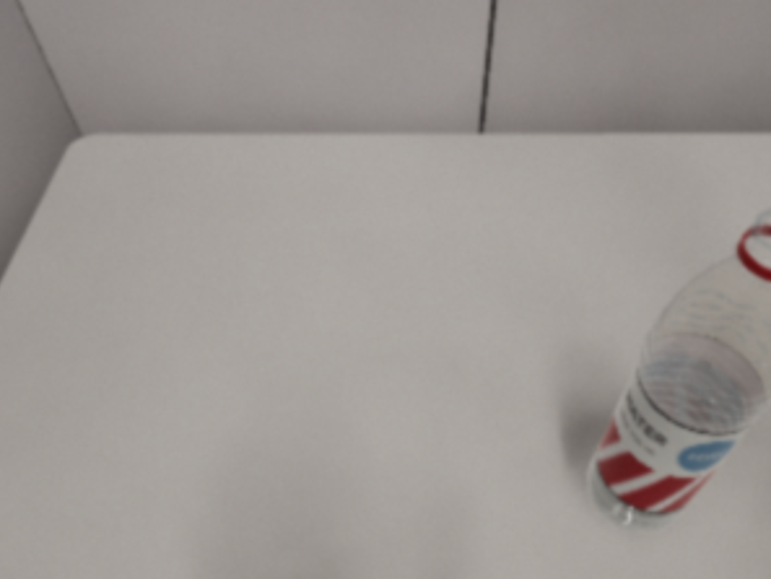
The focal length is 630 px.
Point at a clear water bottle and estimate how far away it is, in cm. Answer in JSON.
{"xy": [748, 323], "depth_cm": 25.6}
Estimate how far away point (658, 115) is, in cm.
71.3
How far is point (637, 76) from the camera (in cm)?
67.1
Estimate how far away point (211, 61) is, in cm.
60.9
